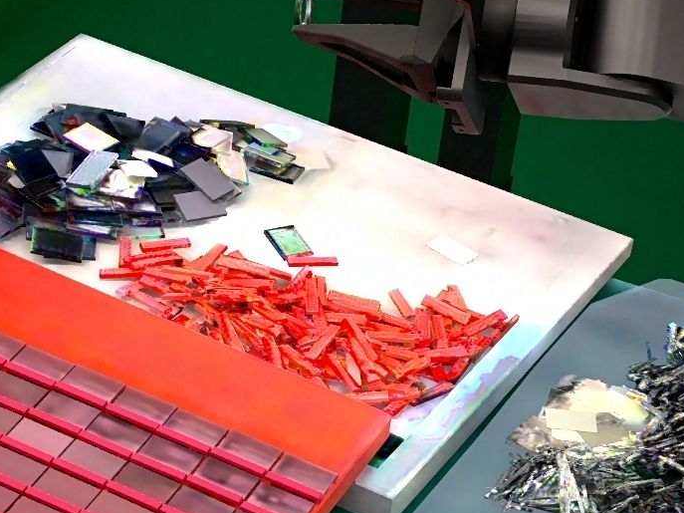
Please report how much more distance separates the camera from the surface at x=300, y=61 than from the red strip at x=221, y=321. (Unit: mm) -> The gap is 1894mm.
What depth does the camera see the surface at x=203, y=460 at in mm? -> Somewhere near 1012mm.
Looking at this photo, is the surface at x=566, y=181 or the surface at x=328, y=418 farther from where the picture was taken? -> The surface at x=566, y=181 is deeper.
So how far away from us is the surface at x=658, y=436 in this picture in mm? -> About 1104mm.
